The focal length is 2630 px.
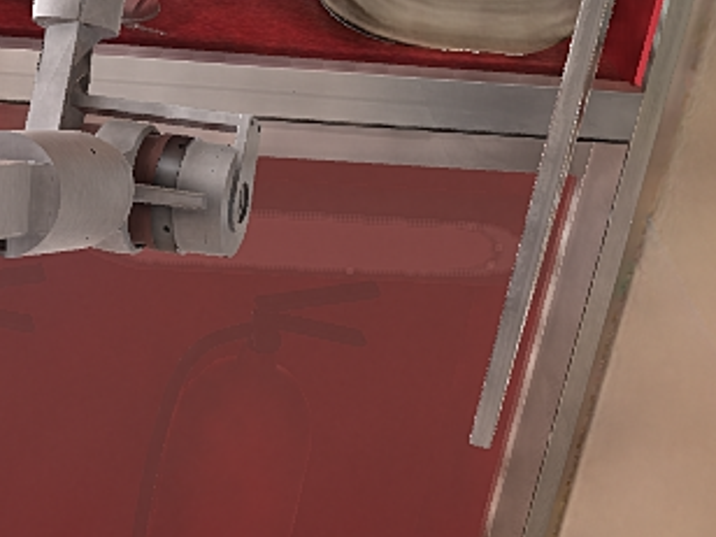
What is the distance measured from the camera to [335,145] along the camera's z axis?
6.843 feet

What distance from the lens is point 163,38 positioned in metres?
2.050

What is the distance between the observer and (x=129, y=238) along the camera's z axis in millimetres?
1527

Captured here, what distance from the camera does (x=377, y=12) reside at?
2107mm

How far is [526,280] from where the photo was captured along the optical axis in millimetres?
1541

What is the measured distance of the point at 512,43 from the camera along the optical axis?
2.153 m

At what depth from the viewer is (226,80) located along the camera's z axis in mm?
2032

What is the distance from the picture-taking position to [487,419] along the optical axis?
158.6 centimetres
